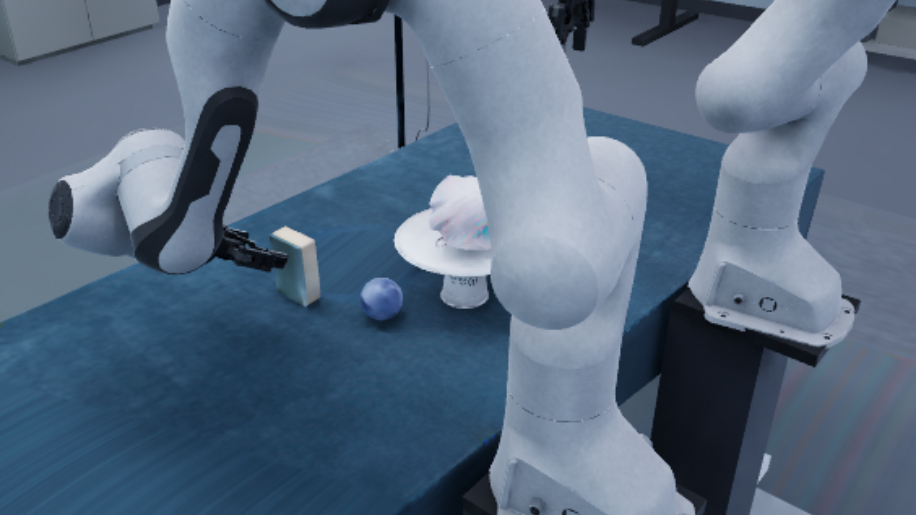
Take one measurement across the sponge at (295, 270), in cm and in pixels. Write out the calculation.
True size ≈ 11.5 cm
Opposite edges: (290, 229), (300, 303)
Apparent size = √((300 - 290)² + (303 - 229)²) = 75 px
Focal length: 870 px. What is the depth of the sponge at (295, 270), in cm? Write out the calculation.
Depth = focal length × true size / apparent size = 870 × 11.5 / 75 = 133.4 cm
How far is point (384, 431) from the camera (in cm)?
108.2
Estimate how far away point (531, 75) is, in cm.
72.5
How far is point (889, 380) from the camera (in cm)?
223.1
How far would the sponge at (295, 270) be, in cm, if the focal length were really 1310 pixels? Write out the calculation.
Depth = focal length × true size / apparent size = 1310 × 11.5 / 75 = 200.9 cm
